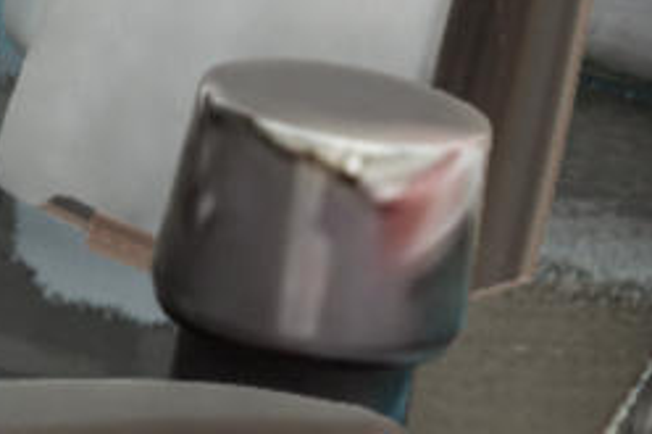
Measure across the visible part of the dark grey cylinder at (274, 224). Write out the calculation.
True size: about 5.4 cm
Endpoints: (166, 203), (472, 265)
Size in the image = sqrt((472 - 166)^2 + (265 - 203)^2) = 312 px
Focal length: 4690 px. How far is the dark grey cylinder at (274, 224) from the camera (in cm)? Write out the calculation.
Depth = focal length * true size / size in the image = 4690 * 5.4 / 312 = 81.2 cm
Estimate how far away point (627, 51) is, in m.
1.092
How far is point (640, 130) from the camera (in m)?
1.068
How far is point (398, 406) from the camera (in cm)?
81.2
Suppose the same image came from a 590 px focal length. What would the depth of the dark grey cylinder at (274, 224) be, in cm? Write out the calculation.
Depth = focal length * true size / size in the image = 590 * 5.4 / 312 = 10.2 cm
